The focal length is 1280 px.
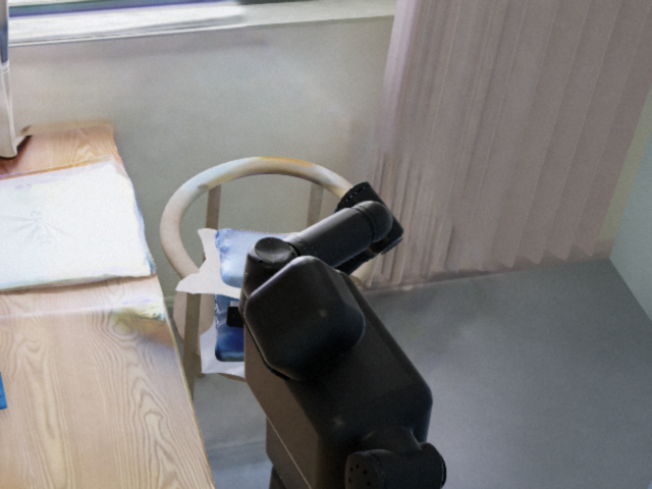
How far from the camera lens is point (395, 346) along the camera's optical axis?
202.0 cm

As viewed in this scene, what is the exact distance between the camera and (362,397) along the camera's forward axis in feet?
6.351

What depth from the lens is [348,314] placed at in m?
1.886

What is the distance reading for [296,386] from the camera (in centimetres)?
197.2

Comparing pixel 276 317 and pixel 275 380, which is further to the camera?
pixel 275 380

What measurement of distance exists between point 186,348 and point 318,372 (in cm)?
110.2

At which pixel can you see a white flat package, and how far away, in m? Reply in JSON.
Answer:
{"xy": [94, 238], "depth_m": 2.775}

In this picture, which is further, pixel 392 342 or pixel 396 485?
pixel 392 342

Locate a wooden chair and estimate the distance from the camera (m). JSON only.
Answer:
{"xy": [172, 217], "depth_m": 2.949}

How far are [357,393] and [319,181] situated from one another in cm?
119.9

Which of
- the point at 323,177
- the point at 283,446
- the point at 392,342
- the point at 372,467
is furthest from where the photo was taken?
the point at 323,177

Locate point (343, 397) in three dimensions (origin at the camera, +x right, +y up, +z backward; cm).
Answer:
(2.7, -23.2, -193.4)

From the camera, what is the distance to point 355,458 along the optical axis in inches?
74.04

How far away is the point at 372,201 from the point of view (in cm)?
239.2

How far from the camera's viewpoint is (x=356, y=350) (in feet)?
6.567

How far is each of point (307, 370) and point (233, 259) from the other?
0.971m

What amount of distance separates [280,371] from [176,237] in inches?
41.75

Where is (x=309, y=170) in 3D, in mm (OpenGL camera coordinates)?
(-40, 178, -3082)

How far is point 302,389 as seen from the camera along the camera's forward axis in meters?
1.963
